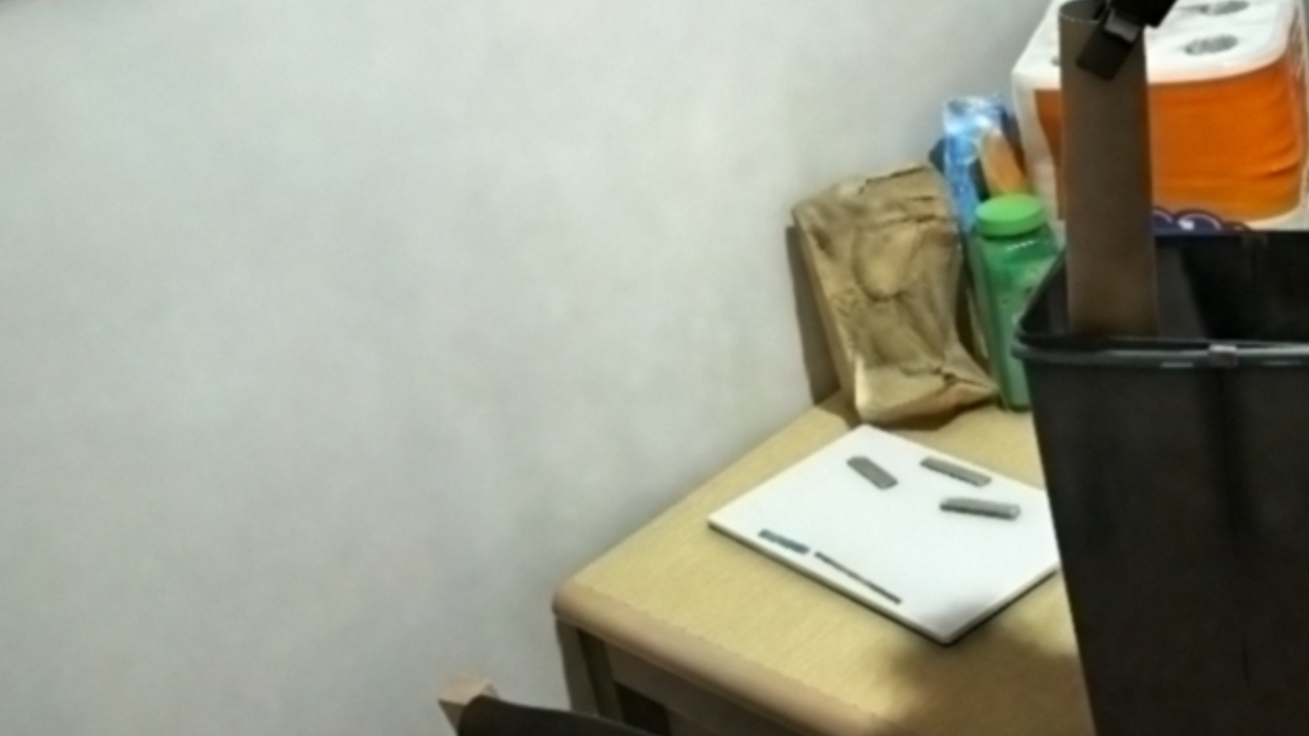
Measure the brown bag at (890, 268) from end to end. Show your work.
Real size ~ 25.7 cm
Endpoints: (864, 173), (936, 430)
Size in pixels = sqrt((936 - 864)**2 + (430 - 173)**2) = 267 px
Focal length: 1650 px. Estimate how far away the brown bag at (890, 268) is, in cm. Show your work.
Depth = focal length * real size / size in pixels = 1650 * 25.7 / 267 = 158.8 cm
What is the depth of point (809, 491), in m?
1.52
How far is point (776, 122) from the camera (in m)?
1.62
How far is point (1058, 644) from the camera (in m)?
1.25
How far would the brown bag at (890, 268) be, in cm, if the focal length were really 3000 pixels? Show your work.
Depth = focal length * real size / size in pixels = 3000 * 25.7 / 267 = 288.8 cm
